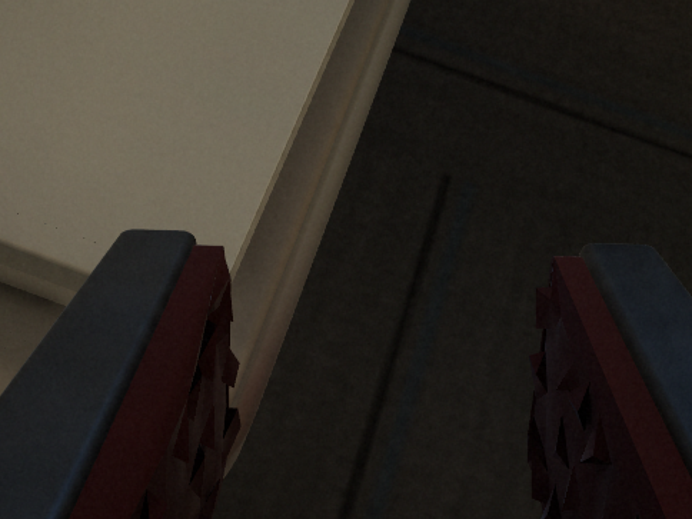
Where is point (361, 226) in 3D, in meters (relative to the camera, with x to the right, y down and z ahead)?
(0.018, -0.040, 1.213)

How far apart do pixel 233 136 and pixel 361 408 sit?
817 mm

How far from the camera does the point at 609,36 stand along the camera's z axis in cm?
144.5

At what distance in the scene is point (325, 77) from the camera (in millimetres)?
366

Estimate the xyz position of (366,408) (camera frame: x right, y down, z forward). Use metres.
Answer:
(0.023, 0.163, 1.102)

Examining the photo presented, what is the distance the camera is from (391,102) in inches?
51.71

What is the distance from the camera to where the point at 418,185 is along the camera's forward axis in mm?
1258

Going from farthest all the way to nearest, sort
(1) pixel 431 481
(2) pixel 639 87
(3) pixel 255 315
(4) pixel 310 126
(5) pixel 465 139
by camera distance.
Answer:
(2) pixel 639 87 → (5) pixel 465 139 → (1) pixel 431 481 → (4) pixel 310 126 → (3) pixel 255 315

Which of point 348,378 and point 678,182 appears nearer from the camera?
point 348,378

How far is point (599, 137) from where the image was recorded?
1.350 meters

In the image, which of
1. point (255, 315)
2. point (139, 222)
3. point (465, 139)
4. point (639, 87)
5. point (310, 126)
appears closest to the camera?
point (139, 222)

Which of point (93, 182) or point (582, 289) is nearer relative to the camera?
point (582, 289)

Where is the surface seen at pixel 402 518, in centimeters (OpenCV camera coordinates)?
(5.9, 27.0, 105.0)

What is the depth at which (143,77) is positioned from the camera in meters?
0.314

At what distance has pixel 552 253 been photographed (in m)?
1.245

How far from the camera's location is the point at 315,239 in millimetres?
339

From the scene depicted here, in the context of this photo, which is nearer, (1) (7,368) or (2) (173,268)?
(2) (173,268)

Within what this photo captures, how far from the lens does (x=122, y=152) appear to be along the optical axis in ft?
0.984

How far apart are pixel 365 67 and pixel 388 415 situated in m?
0.768

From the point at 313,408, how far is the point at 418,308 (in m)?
0.179

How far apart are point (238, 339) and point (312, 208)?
0.188 feet

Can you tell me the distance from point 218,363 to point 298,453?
40.04 inches

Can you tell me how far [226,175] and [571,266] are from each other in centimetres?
24.2
